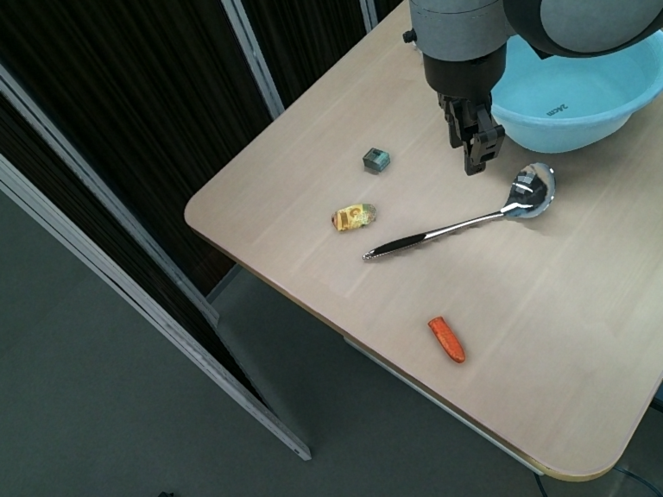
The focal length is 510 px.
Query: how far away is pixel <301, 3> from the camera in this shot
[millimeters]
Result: about 1411 mm
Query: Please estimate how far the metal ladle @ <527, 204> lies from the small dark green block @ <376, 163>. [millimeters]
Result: about 225 mm
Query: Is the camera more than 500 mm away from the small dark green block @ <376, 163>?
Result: yes
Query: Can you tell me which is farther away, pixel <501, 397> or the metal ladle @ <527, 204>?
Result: the metal ladle @ <527, 204>
